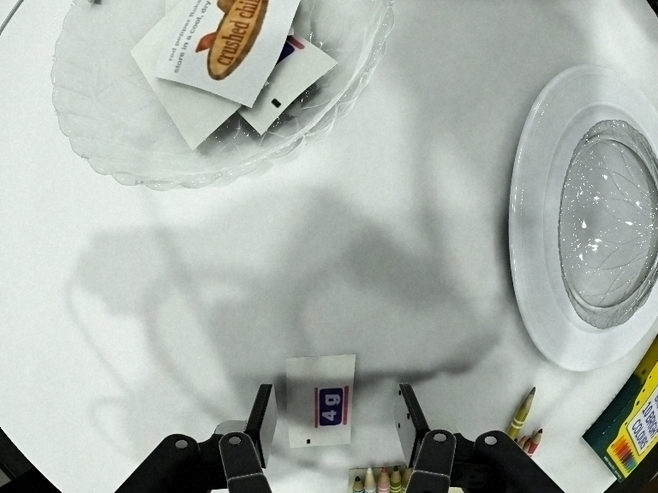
How would the gripper need to translate, in its own coordinates, for its tips to touch the point at (452, 50)? Reply in plain English.
=> That's 5.8 cm to the right, 17.0 cm up and 1.0 cm forward.
Do you know how far the fingertips are from the point at (524, 343)? Reply in plain English.
=> The point at (524, 343) is 10.9 cm away.
Along the gripper's forward direction, how far do the fingertips have left to the point at (48, 31)? Reply in plain English.
=> Looks like 0.7 cm.
